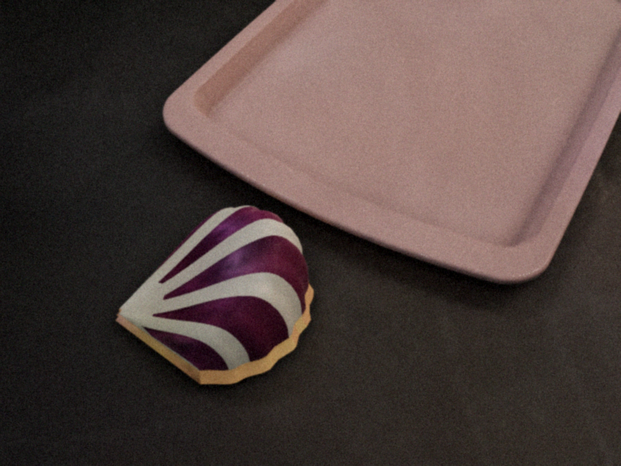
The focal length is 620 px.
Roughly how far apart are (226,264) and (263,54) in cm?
12.5

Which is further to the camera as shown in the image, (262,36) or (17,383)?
(262,36)

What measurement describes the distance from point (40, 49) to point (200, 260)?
0.149 metres

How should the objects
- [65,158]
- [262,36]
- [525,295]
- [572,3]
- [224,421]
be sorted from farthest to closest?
[572,3], [262,36], [65,158], [525,295], [224,421]

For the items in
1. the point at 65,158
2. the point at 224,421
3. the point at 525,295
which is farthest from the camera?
the point at 65,158

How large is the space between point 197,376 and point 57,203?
0.284ft

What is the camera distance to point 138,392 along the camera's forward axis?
173mm

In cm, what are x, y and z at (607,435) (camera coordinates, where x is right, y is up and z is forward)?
(8.1, -5.6, 17.0)

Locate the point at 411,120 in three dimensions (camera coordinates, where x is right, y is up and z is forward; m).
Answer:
(0.040, 0.044, 0.243)

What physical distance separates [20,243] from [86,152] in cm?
4.4

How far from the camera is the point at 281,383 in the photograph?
17.6 centimetres

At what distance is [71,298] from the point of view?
191 mm

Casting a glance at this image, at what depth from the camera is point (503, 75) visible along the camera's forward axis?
0.263 meters

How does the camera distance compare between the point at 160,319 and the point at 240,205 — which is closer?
the point at 160,319

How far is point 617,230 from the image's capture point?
0.707 ft

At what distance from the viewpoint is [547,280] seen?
0.201 meters

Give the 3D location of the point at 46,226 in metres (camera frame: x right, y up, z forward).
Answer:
(-0.089, 0.002, 0.208)

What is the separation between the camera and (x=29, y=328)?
0.606ft

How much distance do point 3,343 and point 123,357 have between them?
0.117ft

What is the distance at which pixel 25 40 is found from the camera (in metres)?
0.271

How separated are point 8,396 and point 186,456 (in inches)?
2.10

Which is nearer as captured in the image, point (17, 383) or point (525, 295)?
point (17, 383)

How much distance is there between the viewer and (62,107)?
0.245m
